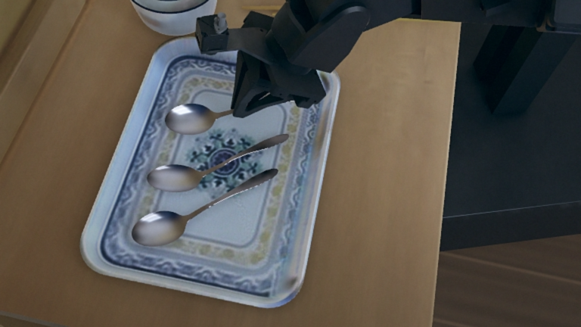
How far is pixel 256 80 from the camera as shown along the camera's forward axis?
0.57 meters

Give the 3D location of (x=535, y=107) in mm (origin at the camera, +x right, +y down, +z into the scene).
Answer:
(557, -126, 1322)

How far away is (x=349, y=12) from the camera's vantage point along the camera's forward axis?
1.672 ft

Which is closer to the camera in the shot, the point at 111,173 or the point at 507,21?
the point at 507,21

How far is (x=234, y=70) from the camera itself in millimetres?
707

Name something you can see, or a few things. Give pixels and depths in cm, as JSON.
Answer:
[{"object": "white bowl", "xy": [148, 16], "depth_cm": 69.0}, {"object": "steel spoon", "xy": [181, 123], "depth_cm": 64.7}]

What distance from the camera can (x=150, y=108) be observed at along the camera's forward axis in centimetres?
67.3

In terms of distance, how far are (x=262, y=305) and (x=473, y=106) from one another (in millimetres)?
921

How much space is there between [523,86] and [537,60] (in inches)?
3.48

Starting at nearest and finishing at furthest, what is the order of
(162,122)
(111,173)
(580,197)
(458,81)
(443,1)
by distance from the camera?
(443,1), (111,173), (162,122), (580,197), (458,81)

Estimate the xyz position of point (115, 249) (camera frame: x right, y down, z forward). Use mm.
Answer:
(-177, 87, 590)

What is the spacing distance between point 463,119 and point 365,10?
33.29 inches

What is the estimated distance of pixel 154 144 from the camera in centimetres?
65.2

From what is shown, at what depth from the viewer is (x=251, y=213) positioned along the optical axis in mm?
616

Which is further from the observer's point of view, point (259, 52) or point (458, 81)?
point (458, 81)

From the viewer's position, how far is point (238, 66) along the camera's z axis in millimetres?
605

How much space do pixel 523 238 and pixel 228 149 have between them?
96.2cm

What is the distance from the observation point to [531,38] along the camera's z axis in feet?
3.65
